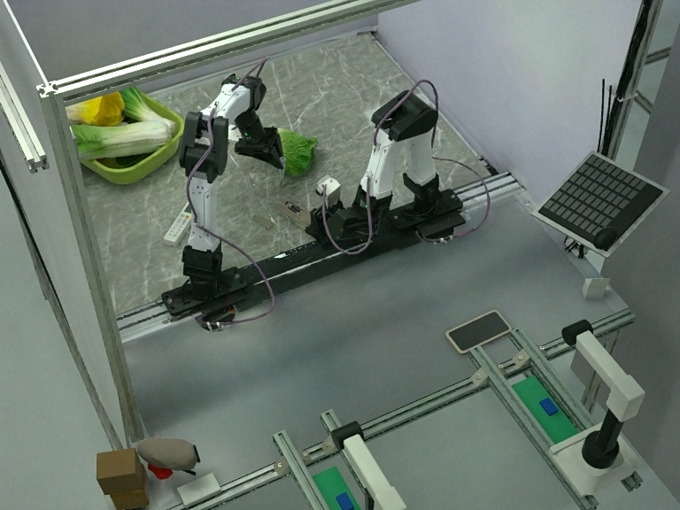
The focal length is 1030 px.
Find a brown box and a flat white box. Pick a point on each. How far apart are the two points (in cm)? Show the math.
Brown box: at (127, 483), depth ≈ 205.7 cm
Flat white box: at (196, 490), depth ≈ 213.9 cm
Difference across the image ≈ 12.9 cm
Depth difference = 213.9 − 205.7 = 8.2 cm
Straight-line distance = √(difference across the image² + depth difference²) = √(12.9² + 8.2²) = 15.3 cm
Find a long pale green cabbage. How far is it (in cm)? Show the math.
Location: (147, 136)
Edge pixels: (120, 125), (122, 156)
Span in the image = √((122 − 120)² + (156 − 125)²) = 31 px
Actual span ≈ 8.2 cm
Depth = focal length × actual span / span in the image = 1030 × 8.2 / 31 = 272.5 cm
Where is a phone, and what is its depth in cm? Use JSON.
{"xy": [484, 330], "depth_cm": 243.6}
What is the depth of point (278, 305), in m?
2.488
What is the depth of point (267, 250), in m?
2.611
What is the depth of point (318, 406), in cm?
229.9
